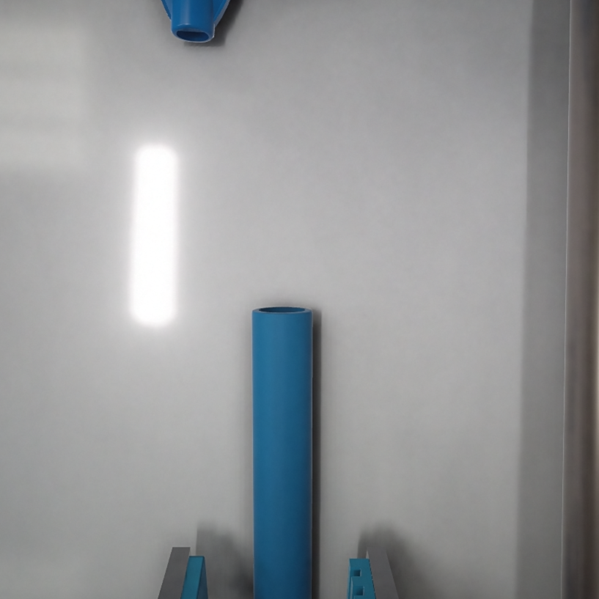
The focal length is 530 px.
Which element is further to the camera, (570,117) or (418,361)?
(418,361)

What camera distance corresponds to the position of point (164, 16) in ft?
0.353

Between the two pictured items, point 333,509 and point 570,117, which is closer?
point 570,117

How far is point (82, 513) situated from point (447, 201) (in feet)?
0.344

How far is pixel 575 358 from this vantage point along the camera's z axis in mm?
61

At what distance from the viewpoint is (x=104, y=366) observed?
114mm

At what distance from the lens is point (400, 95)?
0.111 m

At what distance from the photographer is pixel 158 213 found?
0.365ft

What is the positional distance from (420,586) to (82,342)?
3.65 inches

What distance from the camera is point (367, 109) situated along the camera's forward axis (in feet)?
0.363

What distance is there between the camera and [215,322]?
0.114 m

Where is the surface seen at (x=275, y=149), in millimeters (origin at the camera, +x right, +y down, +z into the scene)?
(-5, -31, 111)

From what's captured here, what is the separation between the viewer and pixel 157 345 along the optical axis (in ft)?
0.374

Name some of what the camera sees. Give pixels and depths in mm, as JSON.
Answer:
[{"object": "blue handle grip", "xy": [283, 379], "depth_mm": 102}]

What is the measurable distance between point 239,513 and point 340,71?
0.320ft

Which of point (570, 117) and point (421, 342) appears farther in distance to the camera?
point (421, 342)

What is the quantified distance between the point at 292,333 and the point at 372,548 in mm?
46

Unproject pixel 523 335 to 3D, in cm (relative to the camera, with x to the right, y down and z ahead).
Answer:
(4.8, 0.8, 11.6)
